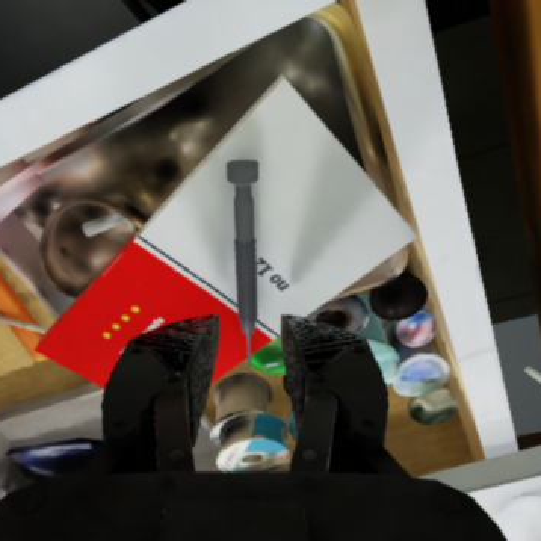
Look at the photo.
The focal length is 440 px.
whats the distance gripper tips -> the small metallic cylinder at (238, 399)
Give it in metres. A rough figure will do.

0.12 m

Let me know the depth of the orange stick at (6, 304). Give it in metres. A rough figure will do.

0.27 m

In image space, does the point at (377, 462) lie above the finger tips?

no

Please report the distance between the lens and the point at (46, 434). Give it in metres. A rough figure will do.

0.35 m

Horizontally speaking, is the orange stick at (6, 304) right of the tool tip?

no

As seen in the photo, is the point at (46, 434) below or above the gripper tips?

below

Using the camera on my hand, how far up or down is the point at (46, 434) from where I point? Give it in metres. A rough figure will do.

down by 0.14 m

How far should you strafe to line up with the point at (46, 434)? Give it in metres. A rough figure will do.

left by 0.16 m

